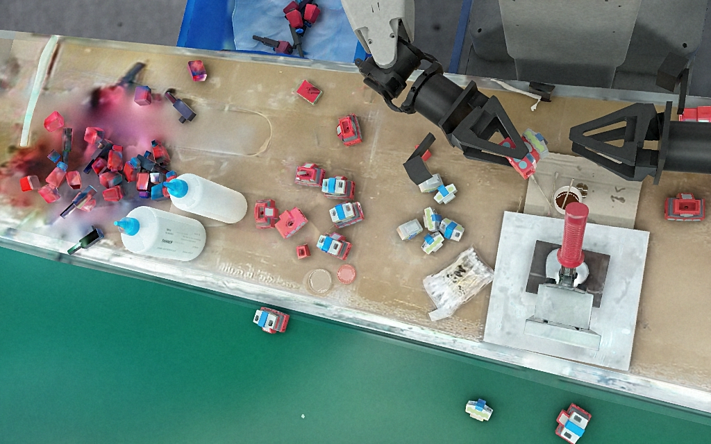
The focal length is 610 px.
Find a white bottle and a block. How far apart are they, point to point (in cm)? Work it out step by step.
White bottle: pixel (157, 226), depth ≈ 95.7 cm
Block: pixel (537, 150), depth ≈ 72.5 cm
Gap in the image plane ≈ 53.6 cm
Depth gap = 95.7 - 72.5 = 23.2 cm
Total distance = √(gap in the image plane² + depth gap²) = √(53.6² + 23.2²) = 58.4 cm
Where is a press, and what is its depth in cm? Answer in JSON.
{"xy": [602, 329], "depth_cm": 85.7}
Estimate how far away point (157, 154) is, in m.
1.12
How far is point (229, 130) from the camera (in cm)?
111.2
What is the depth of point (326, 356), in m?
1.00
